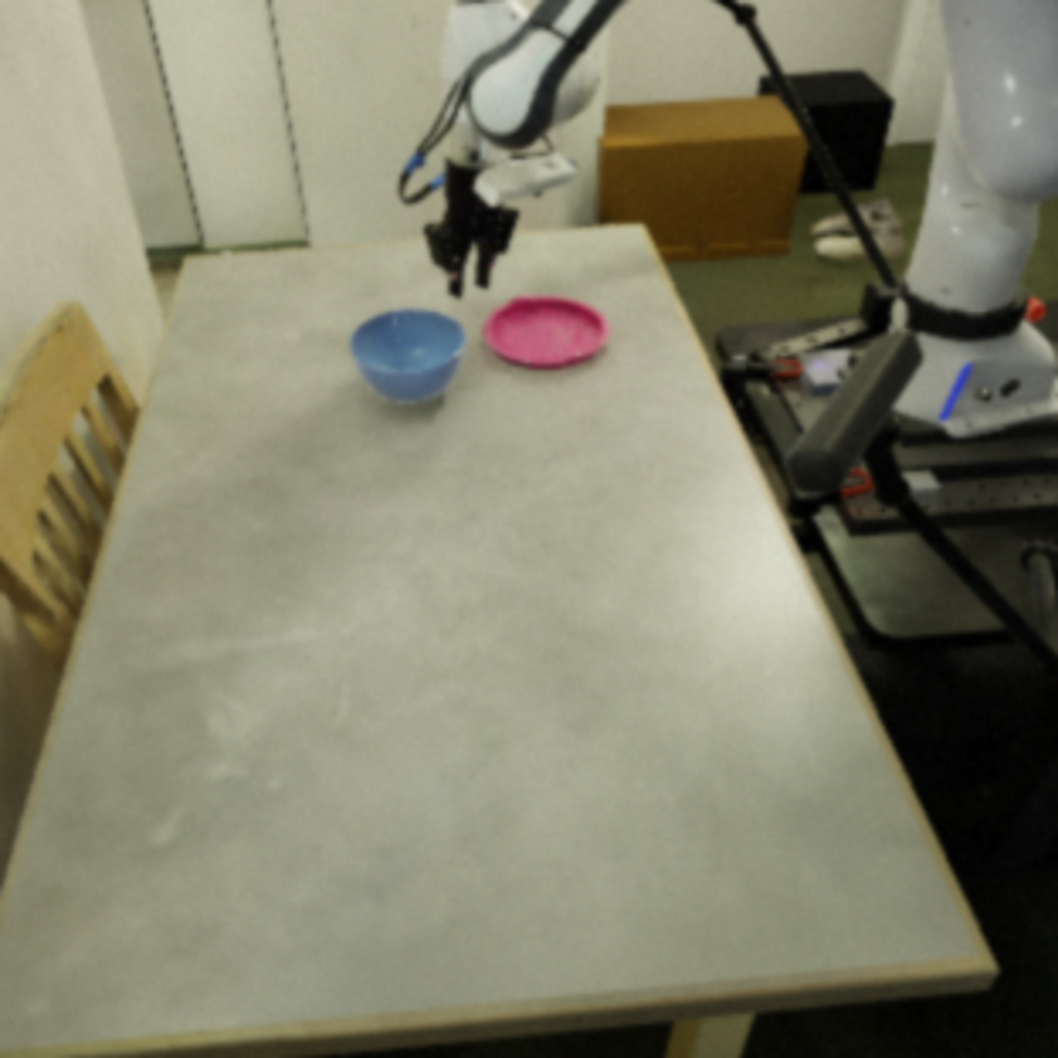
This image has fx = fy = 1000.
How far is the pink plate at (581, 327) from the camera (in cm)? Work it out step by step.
True span ≈ 17.8 cm
Edge pixels: (481, 332), (609, 332)
Apparent span = 609 - 481 = 128 px
Distance = focal length * true span / apparent span = 1000 * 17.8 / 128 = 139.1 cm
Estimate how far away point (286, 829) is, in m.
0.84
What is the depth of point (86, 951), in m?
0.77
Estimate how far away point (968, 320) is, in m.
1.07
